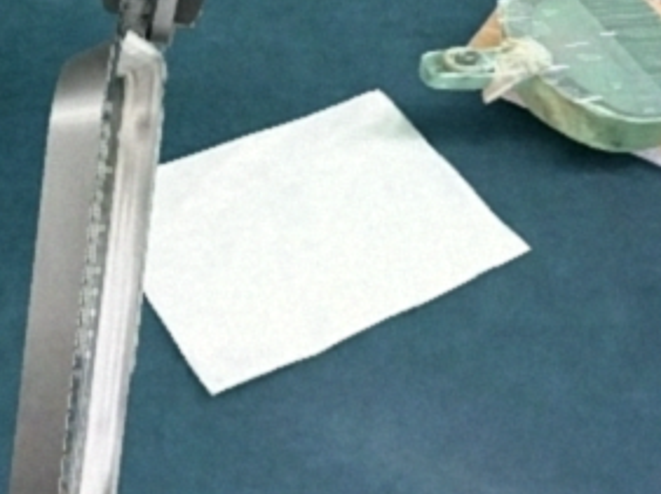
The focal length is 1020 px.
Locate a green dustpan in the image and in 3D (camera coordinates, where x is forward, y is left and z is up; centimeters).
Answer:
(563,47), at (64.5, -14.3, 12.4)

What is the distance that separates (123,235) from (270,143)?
25.2 centimetres

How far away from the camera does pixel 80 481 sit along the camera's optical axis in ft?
1.271

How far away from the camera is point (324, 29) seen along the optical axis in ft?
2.301

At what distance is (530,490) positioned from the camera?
0.508 m

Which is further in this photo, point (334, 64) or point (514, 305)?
point (334, 64)

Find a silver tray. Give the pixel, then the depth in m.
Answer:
[85,471], 0.391 m

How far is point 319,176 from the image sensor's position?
61.3 cm

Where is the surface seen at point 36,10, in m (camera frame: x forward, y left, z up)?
(0.682, 0.205, 0.165)

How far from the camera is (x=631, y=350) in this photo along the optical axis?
1.853 ft

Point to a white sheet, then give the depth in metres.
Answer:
[296,268], 0.568 metres

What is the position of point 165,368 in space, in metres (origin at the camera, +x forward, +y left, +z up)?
(0.522, 0.085, -0.062)

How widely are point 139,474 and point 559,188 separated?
304 millimetres

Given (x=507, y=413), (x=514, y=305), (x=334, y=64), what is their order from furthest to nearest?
1. (x=334, y=64)
2. (x=514, y=305)
3. (x=507, y=413)

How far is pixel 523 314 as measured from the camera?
22.45 inches

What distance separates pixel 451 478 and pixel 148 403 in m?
0.149

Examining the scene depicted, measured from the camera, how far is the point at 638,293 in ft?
1.931

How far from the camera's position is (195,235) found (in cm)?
57.3

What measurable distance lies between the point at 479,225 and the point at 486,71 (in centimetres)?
9.1
